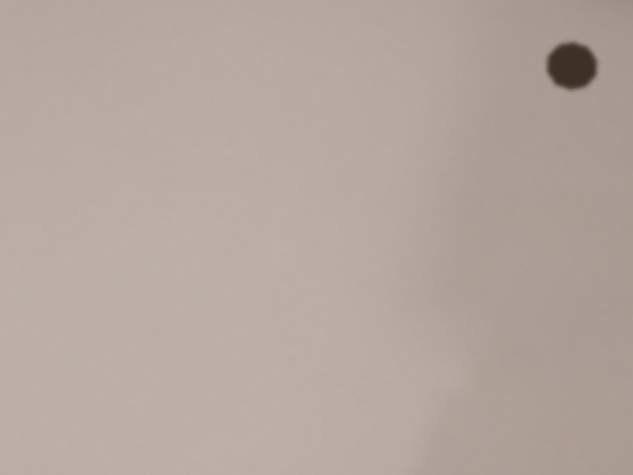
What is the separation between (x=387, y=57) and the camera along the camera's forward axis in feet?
0.684

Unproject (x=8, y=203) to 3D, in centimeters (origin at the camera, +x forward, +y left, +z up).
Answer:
(20.7, 4.2, 0.5)

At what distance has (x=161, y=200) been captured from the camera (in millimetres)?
205

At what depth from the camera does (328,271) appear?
0.200 metres

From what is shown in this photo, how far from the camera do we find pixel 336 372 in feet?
0.641

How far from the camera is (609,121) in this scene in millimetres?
202

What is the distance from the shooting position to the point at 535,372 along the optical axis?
193mm

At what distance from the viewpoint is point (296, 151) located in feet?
0.674

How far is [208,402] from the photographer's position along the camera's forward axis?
196mm

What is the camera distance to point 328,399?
194mm
